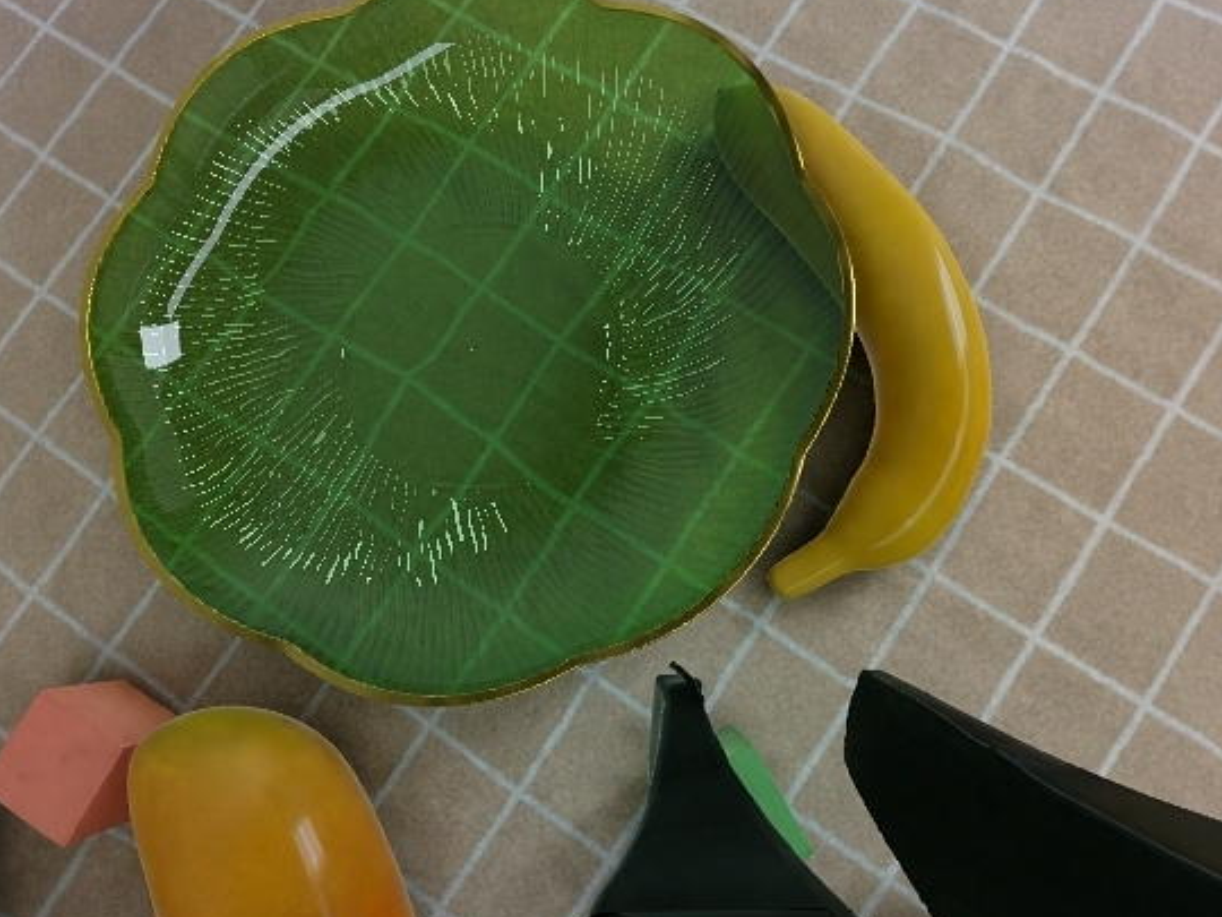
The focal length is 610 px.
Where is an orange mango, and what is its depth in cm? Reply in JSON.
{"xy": [313, 915], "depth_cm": 16.1}
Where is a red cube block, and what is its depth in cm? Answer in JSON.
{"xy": [73, 752], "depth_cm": 18.9}
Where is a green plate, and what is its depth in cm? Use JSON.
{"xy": [616, 272], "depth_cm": 22.8}
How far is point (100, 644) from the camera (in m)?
0.23
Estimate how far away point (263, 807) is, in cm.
16.8
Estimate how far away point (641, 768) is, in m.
0.21
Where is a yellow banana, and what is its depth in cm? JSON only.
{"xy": [897, 327], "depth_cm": 19.0}
